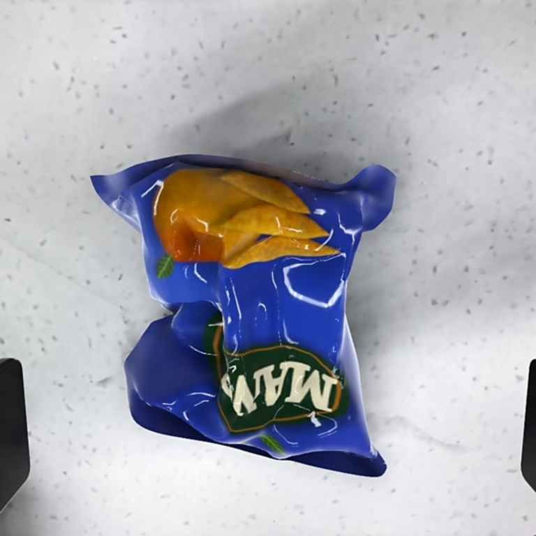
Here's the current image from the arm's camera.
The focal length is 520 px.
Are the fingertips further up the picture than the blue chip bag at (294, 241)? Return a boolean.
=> false
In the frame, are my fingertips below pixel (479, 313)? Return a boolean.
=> true
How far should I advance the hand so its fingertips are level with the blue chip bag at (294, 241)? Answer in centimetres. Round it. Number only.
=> 7
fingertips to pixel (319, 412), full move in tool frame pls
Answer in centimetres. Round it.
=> 2 right, 5 down and 9 forward
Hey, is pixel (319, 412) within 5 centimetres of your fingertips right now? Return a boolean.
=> false
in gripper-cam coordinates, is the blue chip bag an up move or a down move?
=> up
